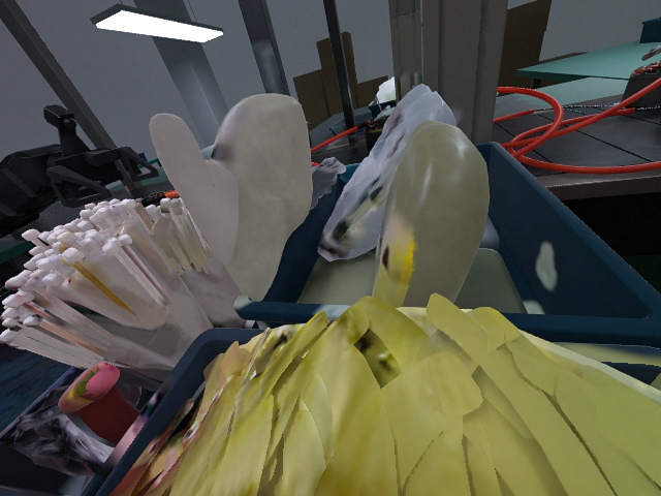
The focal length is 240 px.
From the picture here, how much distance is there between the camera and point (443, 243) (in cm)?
8.2

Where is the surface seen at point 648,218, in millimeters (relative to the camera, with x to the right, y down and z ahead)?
(467, -43, 354)

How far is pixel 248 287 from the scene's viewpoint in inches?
6.61

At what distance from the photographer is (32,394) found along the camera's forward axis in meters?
0.265

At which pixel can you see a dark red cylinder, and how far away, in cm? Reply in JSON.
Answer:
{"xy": [106, 413], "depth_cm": 11.2}

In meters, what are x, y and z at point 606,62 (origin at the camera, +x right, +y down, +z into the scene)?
(1.177, -0.790, 1.025)

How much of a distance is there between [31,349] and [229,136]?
0.182 metres

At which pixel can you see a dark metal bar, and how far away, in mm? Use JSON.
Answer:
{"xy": [259, 13], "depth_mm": 330}

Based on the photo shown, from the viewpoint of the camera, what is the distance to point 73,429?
0.509 feet

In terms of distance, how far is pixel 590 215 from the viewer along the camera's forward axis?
0.370 meters

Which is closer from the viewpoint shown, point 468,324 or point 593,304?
point 468,324

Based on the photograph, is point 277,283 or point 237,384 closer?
point 237,384

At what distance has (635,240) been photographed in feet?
1.230

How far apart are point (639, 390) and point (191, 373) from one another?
18.4cm

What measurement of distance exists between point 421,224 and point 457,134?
0.044 metres

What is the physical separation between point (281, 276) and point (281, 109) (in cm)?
13.0

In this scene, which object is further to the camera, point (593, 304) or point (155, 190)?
point (155, 190)

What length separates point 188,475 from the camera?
0.070m

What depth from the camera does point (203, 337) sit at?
0.484ft
